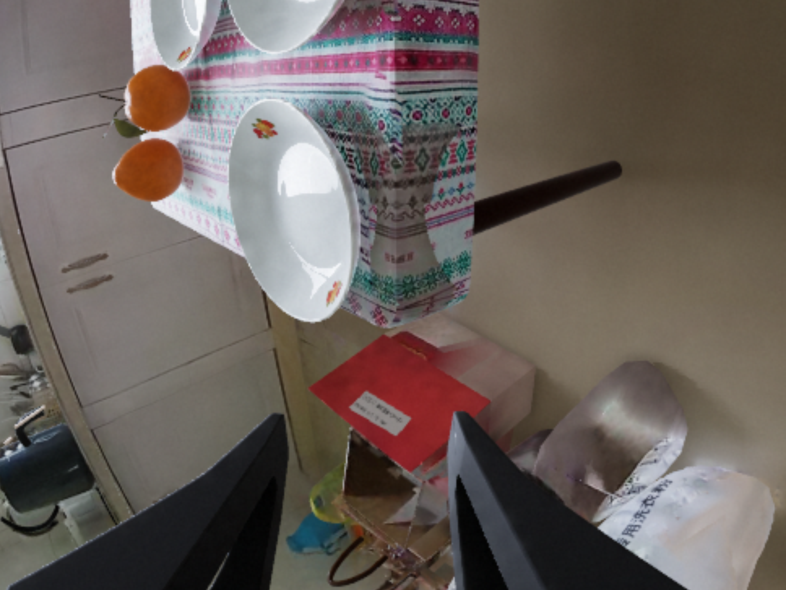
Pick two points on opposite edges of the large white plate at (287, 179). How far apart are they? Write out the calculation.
Real span ≈ 17.5 cm
Opposite edges: (267, 99), (322, 319)
Apparent span = sqrt((322 - 267)^2 + (319 - 99)^2) = 227 px
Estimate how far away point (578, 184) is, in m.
0.61
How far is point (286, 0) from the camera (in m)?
0.34
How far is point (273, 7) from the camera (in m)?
0.34
